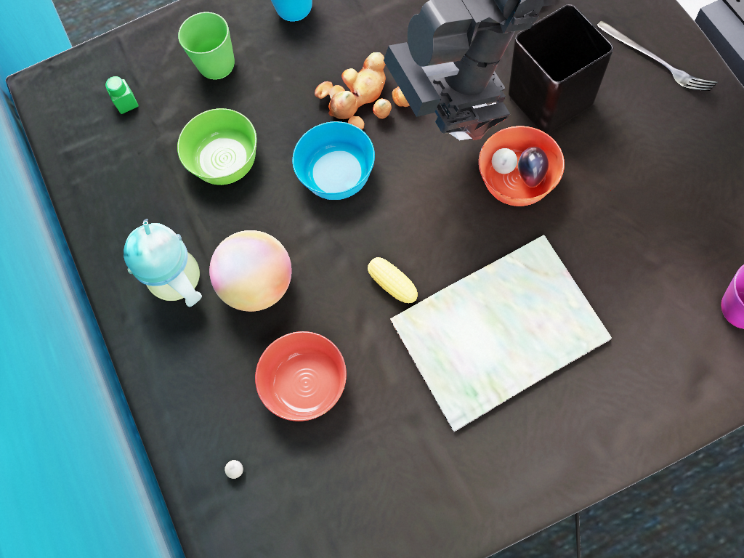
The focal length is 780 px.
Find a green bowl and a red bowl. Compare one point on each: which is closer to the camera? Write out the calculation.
Green bowl: at (204, 151), depth ≈ 117.2 cm
Red bowl: at (289, 373), depth ≈ 103.6 cm
Comparison: 103.6 < 117.2
Closer to the camera: red bowl
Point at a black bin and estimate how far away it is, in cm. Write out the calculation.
Location: (561, 65)
Opposite edges: (515, 103), (599, 30)
Size in pixels = √((599 − 515)² + (103 − 30)²) = 111 px
Actual size ≈ 15.7 cm
Distance from the camera = focal length × actual size / size in pixels = 780 × 15.7 / 111 = 110.3 cm
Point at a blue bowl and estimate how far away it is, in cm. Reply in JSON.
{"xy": [347, 160], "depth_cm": 114.8}
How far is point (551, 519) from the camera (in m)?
0.95
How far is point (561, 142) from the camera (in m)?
1.14
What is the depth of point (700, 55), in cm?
117.3
